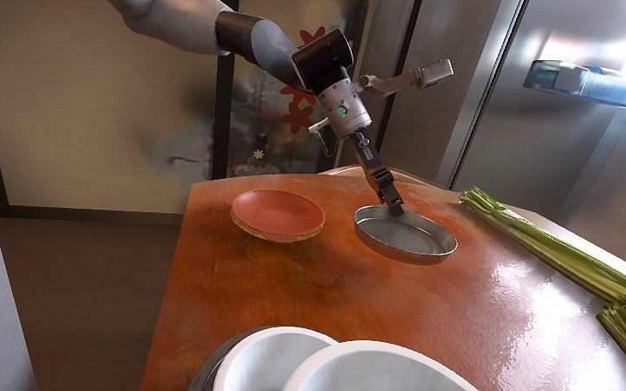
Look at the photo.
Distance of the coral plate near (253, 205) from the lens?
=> 56.3 cm
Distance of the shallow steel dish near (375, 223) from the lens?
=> 49.7 cm
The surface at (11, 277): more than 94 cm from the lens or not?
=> yes
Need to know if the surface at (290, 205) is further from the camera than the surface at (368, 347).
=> yes
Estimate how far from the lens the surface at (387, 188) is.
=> 48.2 cm
